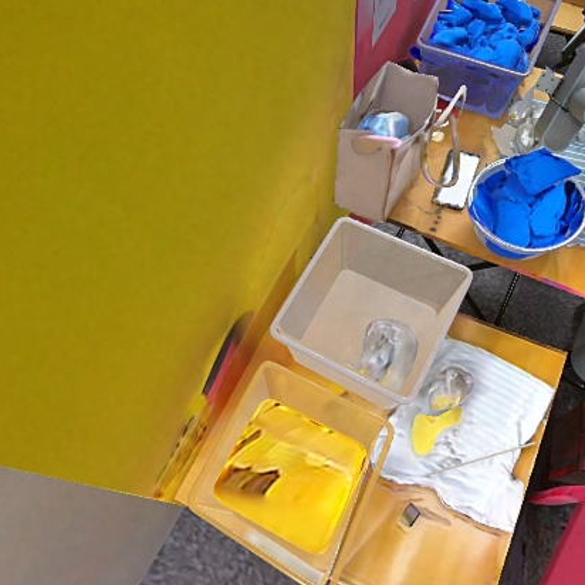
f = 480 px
Question: Could you check if the clear plastic bin at pixel (494, 97) is closer to the camera than 0.53 m? (yes/no)
Answer: No.

Question: Camera-to-beige tote bag at pixel (369, 192) range?
Answer: 1.036 m.

Question: Find the distance between the spot at (510, 27) and the camera.
Answer: 1.168 m.

Question: So how far away from us is the white cloth at pixel (489, 482) in this picture?
Answer: 0.843 m.

